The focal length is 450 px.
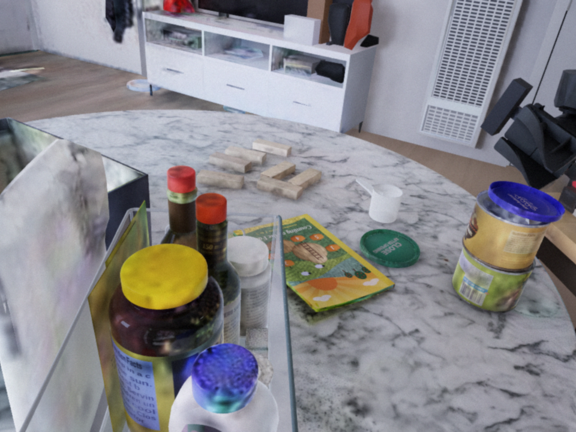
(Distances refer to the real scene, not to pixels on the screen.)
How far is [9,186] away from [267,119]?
85.3cm

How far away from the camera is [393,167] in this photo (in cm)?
89.3

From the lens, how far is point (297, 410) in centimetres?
40.5

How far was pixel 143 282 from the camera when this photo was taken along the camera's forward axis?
0.291 m

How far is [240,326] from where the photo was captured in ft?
1.489

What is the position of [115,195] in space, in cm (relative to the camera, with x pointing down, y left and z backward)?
(-2.2, 18.5, -48.9)

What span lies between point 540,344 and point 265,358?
347 millimetres

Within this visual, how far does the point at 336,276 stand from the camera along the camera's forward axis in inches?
21.93

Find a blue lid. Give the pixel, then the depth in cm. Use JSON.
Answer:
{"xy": [512, 200], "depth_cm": 51.5}

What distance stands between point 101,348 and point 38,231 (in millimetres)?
92

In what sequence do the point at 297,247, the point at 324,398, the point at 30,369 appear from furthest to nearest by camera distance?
the point at 297,247 → the point at 324,398 → the point at 30,369

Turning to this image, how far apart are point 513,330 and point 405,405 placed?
0.189 metres

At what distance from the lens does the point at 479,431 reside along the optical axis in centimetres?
39.8

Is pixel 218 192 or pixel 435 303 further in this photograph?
pixel 218 192

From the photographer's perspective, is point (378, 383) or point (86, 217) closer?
point (86, 217)

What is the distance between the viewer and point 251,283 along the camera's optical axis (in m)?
0.426

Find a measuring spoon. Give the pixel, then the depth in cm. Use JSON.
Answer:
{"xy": [390, 200], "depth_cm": 67.5}

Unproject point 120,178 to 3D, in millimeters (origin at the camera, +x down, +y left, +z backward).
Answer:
(-45, 201, -547)

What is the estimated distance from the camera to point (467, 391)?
435mm
